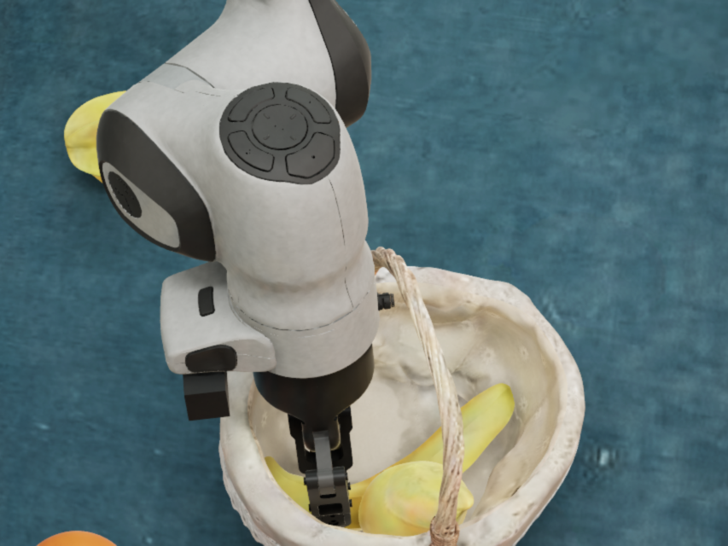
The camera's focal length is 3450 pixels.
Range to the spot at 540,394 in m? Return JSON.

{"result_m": 2.23}

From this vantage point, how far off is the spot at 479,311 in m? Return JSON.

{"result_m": 2.23}

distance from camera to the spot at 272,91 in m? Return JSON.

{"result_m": 1.97}

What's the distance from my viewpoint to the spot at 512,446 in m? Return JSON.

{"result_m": 2.27}

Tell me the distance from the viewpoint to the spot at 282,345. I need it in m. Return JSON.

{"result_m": 2.04}

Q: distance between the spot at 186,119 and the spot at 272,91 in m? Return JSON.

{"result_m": 0.06}

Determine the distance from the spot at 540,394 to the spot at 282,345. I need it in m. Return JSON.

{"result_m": 0.25}

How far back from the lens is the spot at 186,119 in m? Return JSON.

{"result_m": 2.00}

